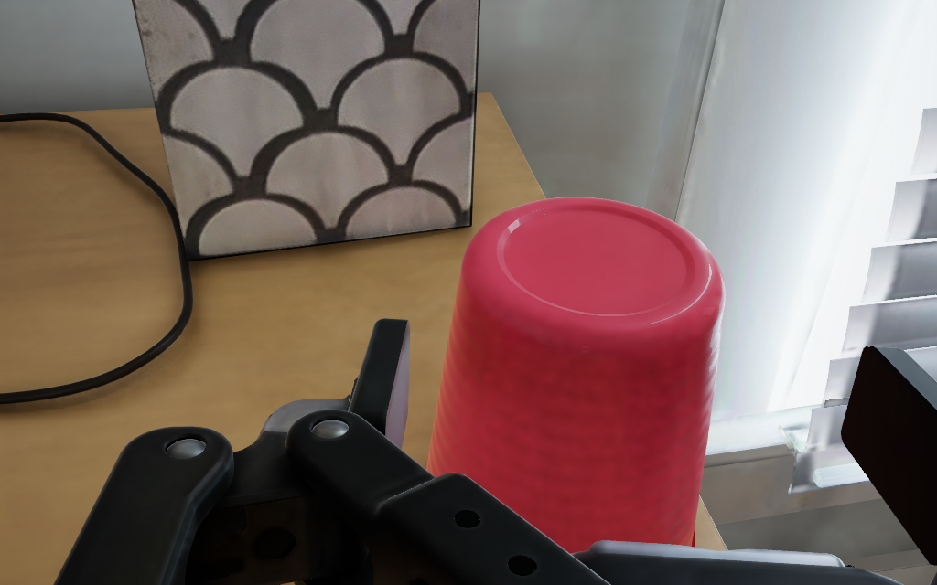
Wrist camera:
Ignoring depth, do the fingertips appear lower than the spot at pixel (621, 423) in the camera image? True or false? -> False
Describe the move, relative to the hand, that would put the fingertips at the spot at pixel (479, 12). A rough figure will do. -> 3cm left, then 6cm up, then 14cm forward
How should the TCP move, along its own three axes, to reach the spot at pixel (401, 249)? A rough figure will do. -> 6cm left, then 3cm down, then 15cm forward
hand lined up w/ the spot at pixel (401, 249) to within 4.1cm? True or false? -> False
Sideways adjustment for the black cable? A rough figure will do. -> 13cm left
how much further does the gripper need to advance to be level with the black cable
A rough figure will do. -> 8cm
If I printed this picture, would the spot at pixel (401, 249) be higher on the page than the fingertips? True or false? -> True
